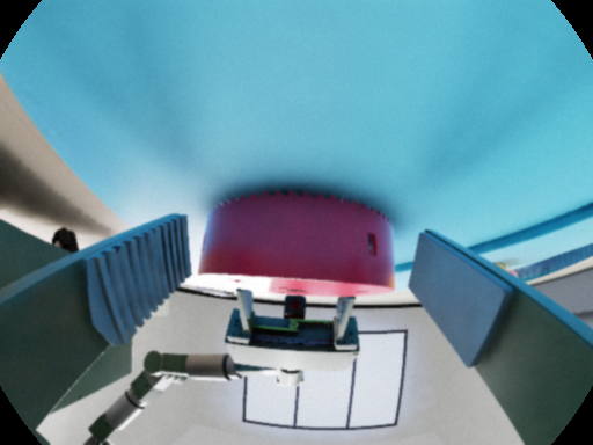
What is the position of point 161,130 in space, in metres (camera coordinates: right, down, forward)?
(-0.042, -0.029, 0.060)

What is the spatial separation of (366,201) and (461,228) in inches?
2.97

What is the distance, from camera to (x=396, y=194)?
89 millimetres

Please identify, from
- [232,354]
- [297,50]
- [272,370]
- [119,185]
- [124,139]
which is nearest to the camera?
[297,50]

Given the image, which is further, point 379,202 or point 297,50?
point 379,202

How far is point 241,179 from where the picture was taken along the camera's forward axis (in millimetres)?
87

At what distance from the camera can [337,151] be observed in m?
0.068

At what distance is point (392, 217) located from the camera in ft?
0.366

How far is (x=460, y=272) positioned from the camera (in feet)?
0.164

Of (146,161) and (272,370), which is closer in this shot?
(146,161)

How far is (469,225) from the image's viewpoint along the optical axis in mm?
112

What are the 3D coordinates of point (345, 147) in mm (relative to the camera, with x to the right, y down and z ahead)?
(15, -22, 66)

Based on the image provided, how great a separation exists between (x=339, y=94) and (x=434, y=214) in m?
0.086

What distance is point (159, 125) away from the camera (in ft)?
0.190

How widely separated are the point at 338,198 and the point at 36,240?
0.844 feet

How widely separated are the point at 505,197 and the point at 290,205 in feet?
0.333

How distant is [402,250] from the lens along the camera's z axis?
0.563 feet
